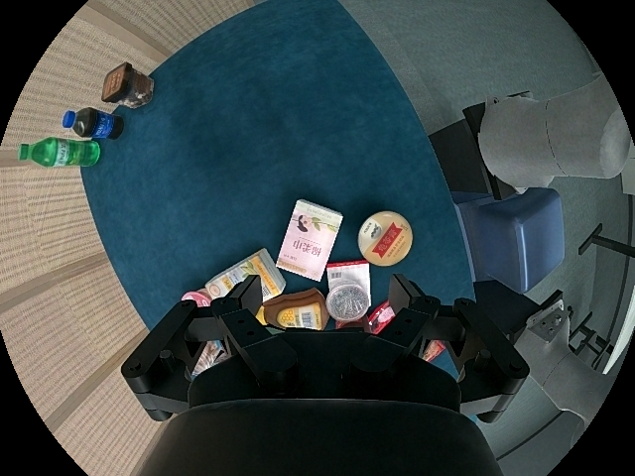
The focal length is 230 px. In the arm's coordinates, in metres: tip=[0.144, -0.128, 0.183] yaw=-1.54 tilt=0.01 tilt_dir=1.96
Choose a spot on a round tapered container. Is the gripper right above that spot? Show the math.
Round tapered container: pixel (376, 246)
Where the gripper would land: (326, 237)
Gap right in the image: about 0.068 m
Gap up in the image: about -0.013 m
Image right, in the arm's axes = (cos(yaw), sin(yaw)) = (cos(-1.54), sin(-1.54)) = (0.031, -1.000)
Image up, in the arm's axes = (-sin(yaw), cos(yaw)) = (1.000, 0.031)
Move = gap right * image right + gap up * image up = 0.068 * (0.031, -1.000) + (-0.013) * (1.000, 0.031) = (-0.011, -0.068) m
Goal = tip + move = (0.144, -0.128) + (-0.011, -0.068) = (0.133, -0.196) m
Distance to move = sqrt((-0.011)^2 + (-0.068)^2) = 0.069 m
Lined up (within 0.02 m)? 0.069 >= 0.02, so no
